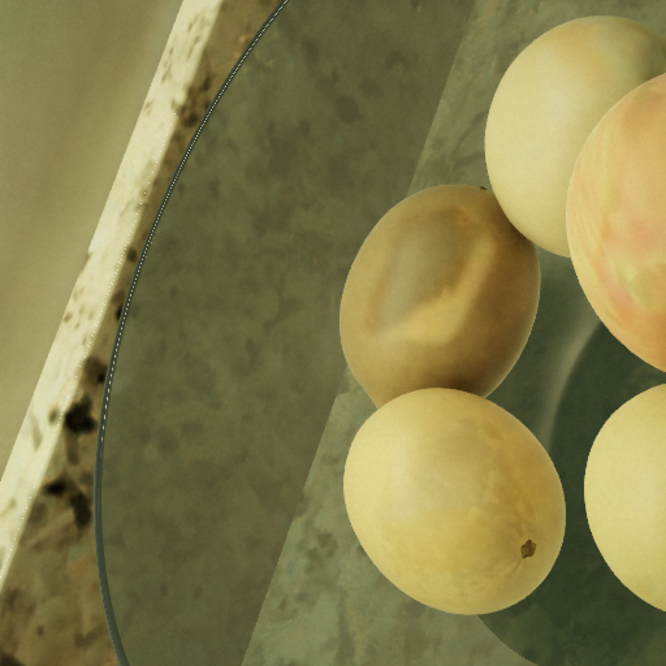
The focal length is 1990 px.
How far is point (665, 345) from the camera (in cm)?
49.6
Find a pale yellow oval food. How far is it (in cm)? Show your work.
Position in the image: (466, 550)
Opposite edges: (370, 416), (539, 585)
Apparent span = sqrt((539 - 370)^2 + (585 - 416)^2) = 239 px
Real span ≈ 6.5 cm
Distance from the camera = focal length * real span / apparent span = 1990 * 6.5 / 239 = 54.1 cm
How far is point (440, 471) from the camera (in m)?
0.528
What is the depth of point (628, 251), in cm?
48.0
